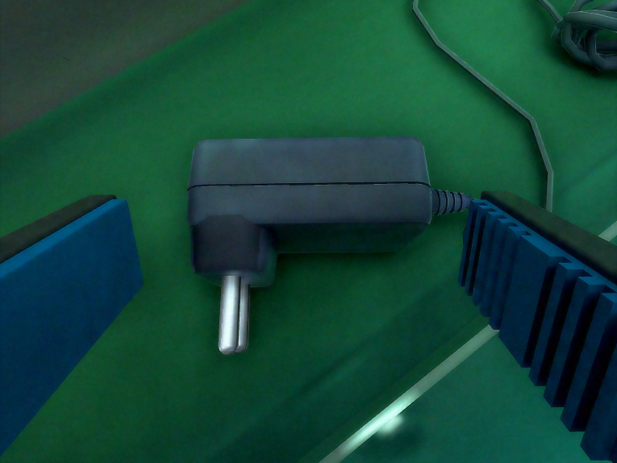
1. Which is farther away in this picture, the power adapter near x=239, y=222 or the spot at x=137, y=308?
the spot at x=137, y=308
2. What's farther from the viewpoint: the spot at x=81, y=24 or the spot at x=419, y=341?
the spot at x=81, y=24
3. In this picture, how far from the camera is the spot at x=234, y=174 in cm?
9.2 centimeters
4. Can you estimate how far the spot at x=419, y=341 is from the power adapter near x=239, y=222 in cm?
6.7 centimeters
